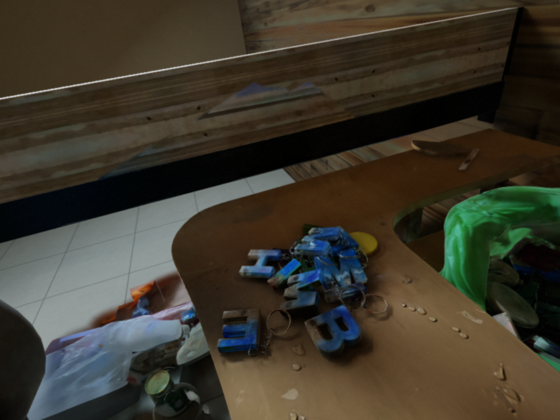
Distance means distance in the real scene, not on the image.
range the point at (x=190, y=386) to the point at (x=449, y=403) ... 0.809 metres
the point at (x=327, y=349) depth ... 0.261 metres
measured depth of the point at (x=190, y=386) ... 0.851 metres
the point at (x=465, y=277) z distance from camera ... 0.317 metres
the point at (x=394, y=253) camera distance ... 0.365 metres
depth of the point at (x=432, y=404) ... 0.224 metres
